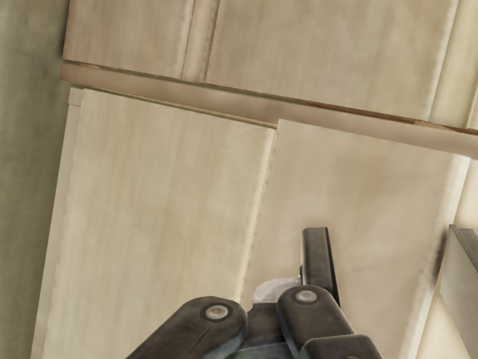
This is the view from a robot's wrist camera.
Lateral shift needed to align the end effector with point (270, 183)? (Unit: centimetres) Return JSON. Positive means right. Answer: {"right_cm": -3.3}
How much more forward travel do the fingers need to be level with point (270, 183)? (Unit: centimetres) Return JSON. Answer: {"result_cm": 3.8}
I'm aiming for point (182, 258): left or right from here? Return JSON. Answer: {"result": "left"}
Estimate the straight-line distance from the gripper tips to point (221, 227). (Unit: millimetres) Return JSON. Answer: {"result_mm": 363}
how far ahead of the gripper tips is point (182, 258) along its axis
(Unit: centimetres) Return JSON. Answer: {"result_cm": 34.1}
